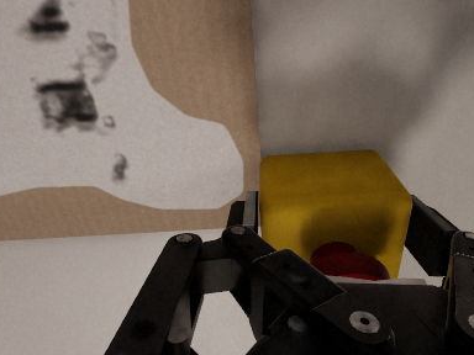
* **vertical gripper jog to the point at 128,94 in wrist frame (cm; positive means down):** -5.6
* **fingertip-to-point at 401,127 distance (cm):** 6.4
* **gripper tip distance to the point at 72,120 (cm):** 14.6
